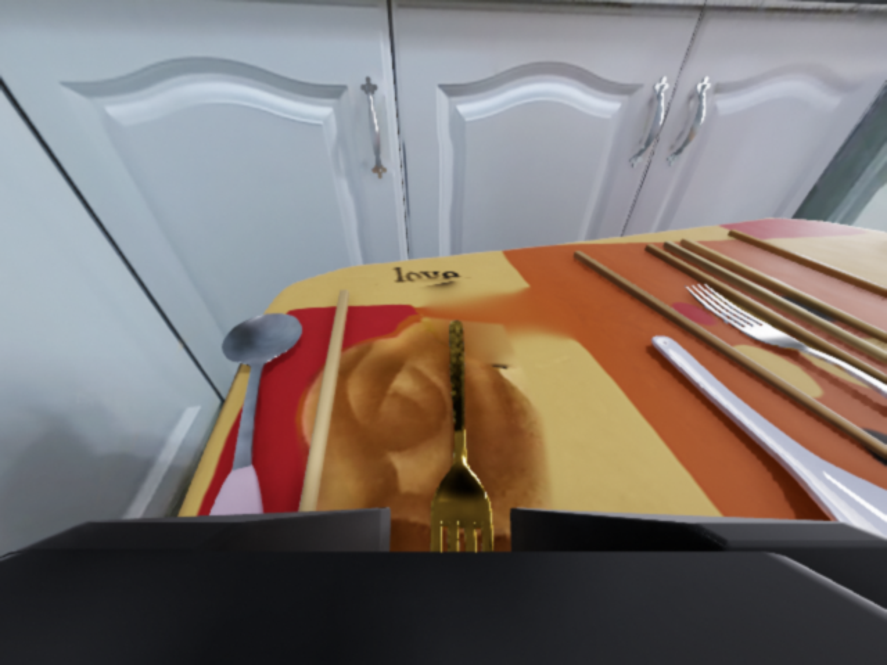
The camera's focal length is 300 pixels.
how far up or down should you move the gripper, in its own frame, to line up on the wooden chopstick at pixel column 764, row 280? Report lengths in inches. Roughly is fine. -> Go 5 inches up.
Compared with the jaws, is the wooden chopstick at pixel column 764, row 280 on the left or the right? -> It's right for the wooden chopstick at pixel column 764, row 280.
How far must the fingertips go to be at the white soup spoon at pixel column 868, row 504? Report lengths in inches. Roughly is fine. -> Estimated at 6 inches.
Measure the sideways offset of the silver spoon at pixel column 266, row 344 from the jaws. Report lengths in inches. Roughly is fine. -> Best guess: 4 inches left.
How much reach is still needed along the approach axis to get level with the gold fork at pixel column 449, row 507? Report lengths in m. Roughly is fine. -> Roughly 0.01 meters.
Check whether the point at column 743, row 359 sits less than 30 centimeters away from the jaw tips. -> yep
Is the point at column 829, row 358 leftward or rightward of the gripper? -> That's right.
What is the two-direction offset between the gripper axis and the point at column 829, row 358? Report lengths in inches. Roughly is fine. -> Move 8 inches right and 2 inches up.
